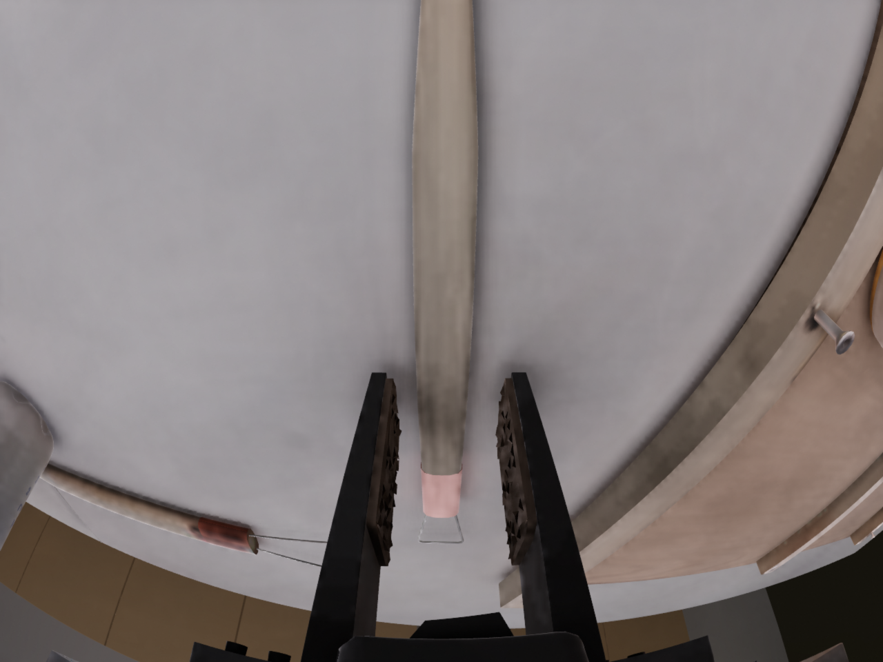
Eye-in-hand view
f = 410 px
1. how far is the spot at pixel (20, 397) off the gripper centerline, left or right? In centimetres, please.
left 23.0cm
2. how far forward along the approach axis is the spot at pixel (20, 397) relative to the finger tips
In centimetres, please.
0.6cm
